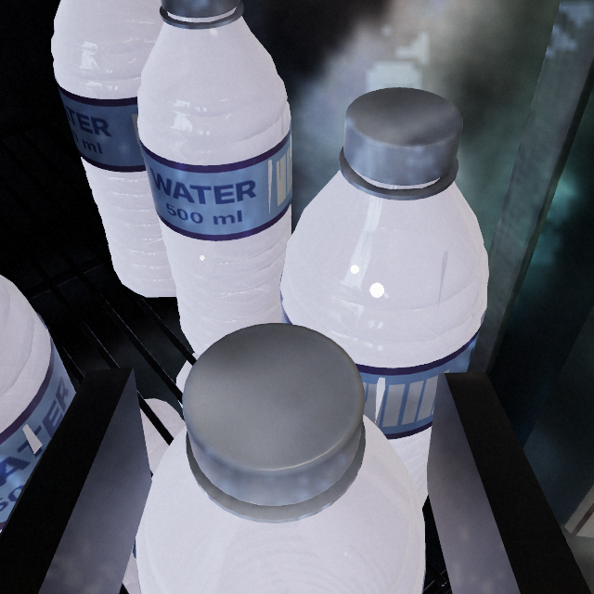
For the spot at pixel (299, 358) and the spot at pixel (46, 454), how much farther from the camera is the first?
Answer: 3.0 cm
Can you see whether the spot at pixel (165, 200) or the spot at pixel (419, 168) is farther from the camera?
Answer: The spot at pixel (165, 200)
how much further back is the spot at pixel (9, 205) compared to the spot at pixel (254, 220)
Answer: 29.6 cm
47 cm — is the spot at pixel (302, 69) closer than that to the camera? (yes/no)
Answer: Yes
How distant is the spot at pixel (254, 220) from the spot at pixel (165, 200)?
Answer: 3.7 cm
